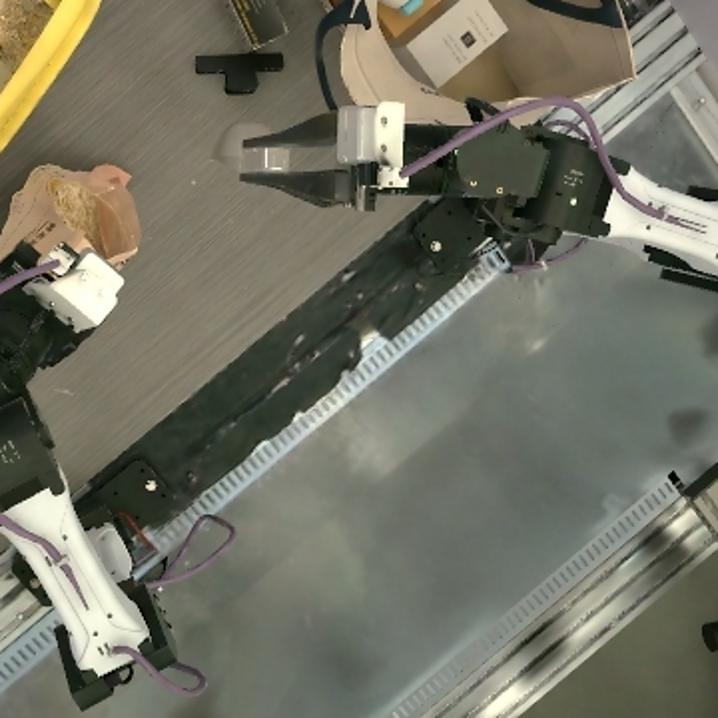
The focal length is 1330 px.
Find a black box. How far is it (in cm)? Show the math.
Pixel: (254, 24)
Opposite edges: (233, 27), (278, 6)
Apparent span = √((278 - 233)² + (27 - 6)²) = 50 px
True span ≈ 5.7 cm
Distance from the camera = focal length · true span / apparent span = 1330 · 5.7 / 50 = 151.6 cm
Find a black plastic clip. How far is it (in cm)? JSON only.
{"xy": [230, 68], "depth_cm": 149.2}
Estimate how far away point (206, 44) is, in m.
1.495
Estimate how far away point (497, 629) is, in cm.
167.9
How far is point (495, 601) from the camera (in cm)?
166.9
